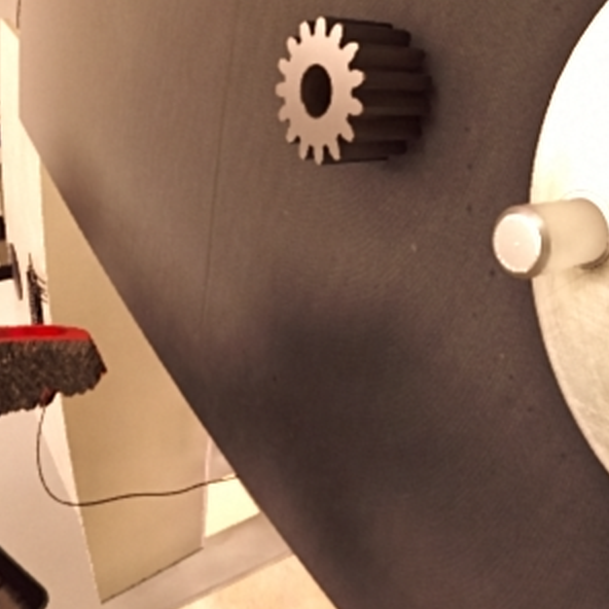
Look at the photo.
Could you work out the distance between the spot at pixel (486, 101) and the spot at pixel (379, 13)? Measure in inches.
2.0 inches
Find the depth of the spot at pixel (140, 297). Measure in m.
0.410 metres
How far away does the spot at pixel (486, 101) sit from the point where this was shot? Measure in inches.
5.9 inches
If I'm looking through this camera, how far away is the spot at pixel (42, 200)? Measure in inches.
41.3 inches
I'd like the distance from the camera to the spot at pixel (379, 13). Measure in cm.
17.5 centimetres
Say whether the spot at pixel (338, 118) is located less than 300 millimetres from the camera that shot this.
yes
